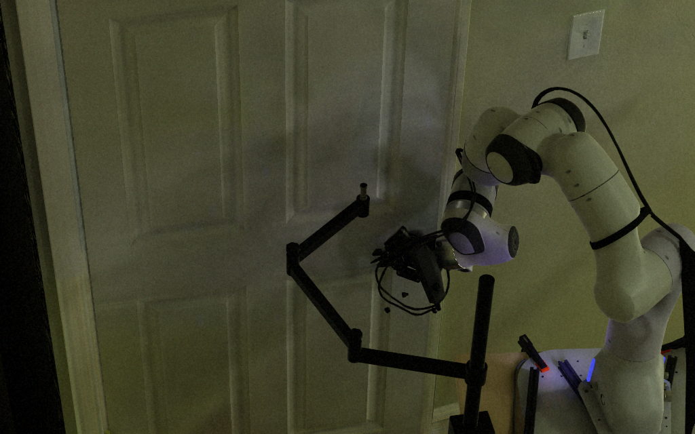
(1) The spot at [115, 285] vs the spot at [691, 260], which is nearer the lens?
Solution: spot at [691, 260]
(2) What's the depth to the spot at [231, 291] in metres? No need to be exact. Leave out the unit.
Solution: 3.7
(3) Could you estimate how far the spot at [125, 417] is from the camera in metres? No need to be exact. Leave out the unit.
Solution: 3.9
